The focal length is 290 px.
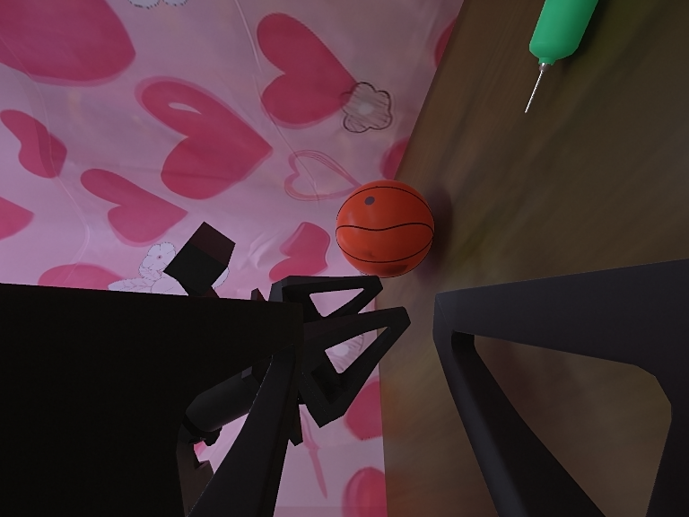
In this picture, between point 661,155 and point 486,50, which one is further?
point 486,50

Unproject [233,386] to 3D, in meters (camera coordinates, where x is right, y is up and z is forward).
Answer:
(-0.071, -0.081, 0.187)

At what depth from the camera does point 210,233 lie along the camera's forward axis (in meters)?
0.18

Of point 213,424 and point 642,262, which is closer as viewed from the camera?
point 642,262

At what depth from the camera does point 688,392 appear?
0.03m

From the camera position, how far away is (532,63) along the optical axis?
0.776 feet

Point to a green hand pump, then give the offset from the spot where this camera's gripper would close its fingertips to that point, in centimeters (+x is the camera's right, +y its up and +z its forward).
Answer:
[571, 26], offset (13.2, 16.1, 9.3)

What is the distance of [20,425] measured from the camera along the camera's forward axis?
1.4cm

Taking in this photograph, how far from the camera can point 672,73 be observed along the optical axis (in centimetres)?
14.1

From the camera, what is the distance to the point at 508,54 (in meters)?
0.27

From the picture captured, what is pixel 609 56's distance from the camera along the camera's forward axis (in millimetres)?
173

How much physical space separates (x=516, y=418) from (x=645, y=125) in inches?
7.11

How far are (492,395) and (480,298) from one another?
0.02m

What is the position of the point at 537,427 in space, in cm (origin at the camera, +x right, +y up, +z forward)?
(12.9, -11.3, 19.6)

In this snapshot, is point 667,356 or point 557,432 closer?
point 667,356

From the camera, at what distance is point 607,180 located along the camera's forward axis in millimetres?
166

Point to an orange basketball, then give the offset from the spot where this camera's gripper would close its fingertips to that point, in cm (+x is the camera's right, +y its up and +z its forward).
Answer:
[399, 237], offset (5.5, 4.2, 24.3)

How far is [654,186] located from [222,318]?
0.20 m

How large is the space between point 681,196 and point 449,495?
310 mm
